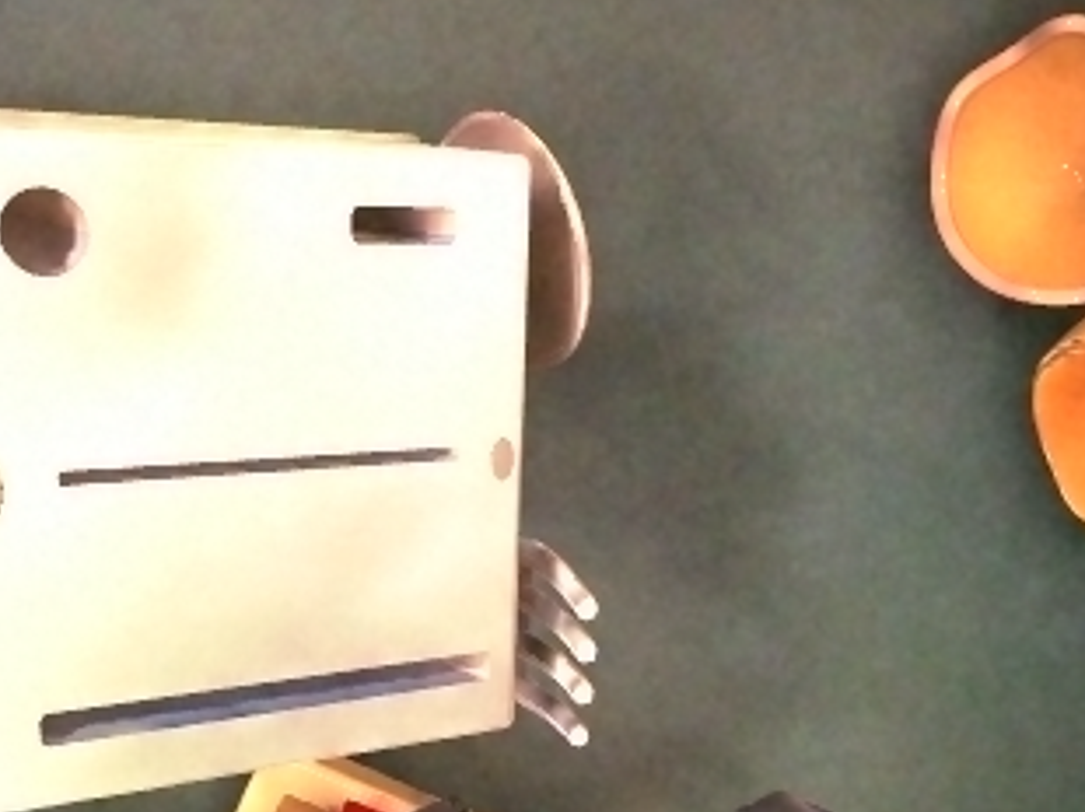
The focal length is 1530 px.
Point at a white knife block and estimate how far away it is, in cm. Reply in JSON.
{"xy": [236, 554], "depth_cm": 16.4}
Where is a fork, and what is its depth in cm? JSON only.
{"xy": [561, 617], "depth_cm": 19.6}
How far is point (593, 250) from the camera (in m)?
0.271
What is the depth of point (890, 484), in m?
0.284
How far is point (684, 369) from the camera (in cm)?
27.7
